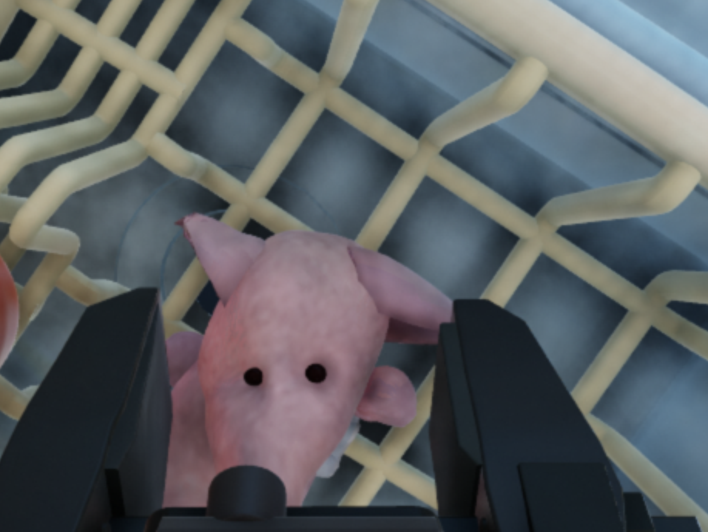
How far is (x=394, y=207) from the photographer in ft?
0.626

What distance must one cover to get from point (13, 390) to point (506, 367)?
3.60 inches

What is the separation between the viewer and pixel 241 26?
6.83 inches

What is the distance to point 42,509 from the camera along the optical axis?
117mm

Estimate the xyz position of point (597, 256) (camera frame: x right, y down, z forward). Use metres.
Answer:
(0.048, -0.002, 0.202)

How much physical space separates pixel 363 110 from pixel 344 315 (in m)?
0.043

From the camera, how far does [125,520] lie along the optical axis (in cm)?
12.8

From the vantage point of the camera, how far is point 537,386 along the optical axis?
13.9 centimetres

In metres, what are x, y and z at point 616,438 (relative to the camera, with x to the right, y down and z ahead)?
(0.049, 0.032, 0.193)

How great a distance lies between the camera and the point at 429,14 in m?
0.148

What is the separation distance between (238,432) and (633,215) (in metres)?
0.069

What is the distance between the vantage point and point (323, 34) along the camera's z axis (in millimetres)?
196

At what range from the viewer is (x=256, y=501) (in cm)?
8.6

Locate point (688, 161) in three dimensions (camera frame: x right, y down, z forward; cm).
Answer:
(4.5, -1.4, 13.8)

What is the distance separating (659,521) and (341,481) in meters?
0.087

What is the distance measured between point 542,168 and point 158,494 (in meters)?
0.099

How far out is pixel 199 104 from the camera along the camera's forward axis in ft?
0.647
